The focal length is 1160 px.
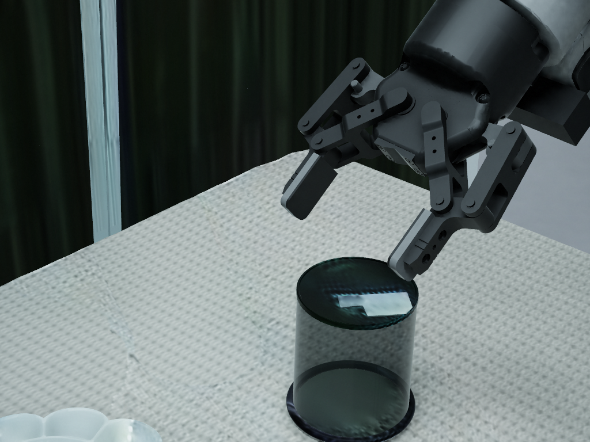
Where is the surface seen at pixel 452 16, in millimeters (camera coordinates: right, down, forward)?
(90, -117, 664)

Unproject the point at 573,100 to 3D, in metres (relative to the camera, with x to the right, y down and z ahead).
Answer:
(0.169, -0.073, 0.706)

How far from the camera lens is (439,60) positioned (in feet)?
2.17

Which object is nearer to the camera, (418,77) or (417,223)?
(417,223)

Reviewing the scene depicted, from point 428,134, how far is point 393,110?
3.3 centimetres

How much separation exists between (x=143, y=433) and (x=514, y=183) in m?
0.30

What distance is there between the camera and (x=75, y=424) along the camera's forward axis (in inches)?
30.87

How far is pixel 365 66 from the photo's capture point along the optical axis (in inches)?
28.21

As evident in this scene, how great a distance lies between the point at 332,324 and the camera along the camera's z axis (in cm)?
74.0

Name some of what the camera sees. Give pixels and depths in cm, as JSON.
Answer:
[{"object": "black pen holder", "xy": [333, 319], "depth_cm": 74.1}]

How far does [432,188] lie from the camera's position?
2.119 feet

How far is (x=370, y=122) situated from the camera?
68.8 cm

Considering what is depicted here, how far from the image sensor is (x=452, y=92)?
0.67 meters

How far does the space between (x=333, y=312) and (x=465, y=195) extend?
152 millimetres

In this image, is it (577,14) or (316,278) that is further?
(316,278)

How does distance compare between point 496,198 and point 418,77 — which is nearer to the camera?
point 496,198

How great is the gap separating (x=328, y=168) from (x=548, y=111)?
0.14 metres

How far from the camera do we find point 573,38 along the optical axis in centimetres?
68.0
